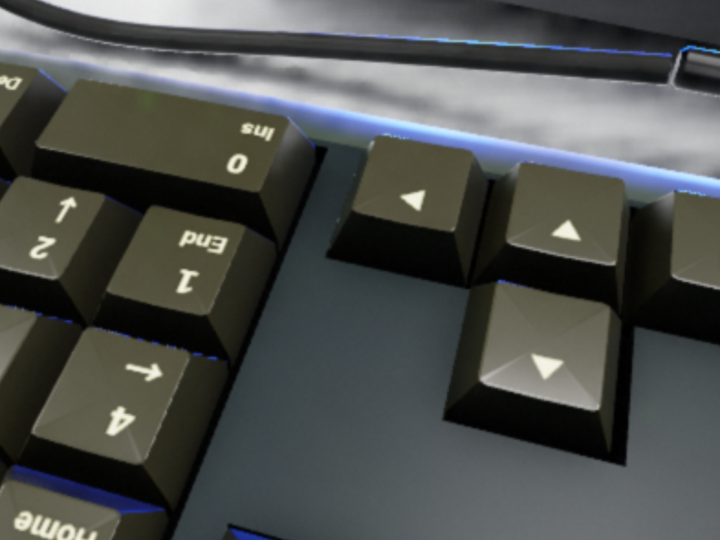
I need the actual distance from the spot at pixel (x=239, y=359) to the spot at pixel (x=272, y=398), not the on-screen one. (in centimetres) Just the number. 0.9
What's the depth of the spot at pixel (x=239, y=359) in this frame in centimetres? Just the number. 10.5
Estimate how far from the lens the spot at pixel (x=548, y=350) is. (in centimetres) Just the number. 9.7
How far does the spot at pixel (x=272, y=398) lie from the point of view of this shot in centimetres? Just the number. 9.8
How far off is the spot at pixel (x=651, y=367) from whoever took this picture in centimetres? Just the number. 10.3
Tell me the distance from the viewpoint to the spot at pixel (x=367, y=504). (in centimetres) Just the number. 9.1
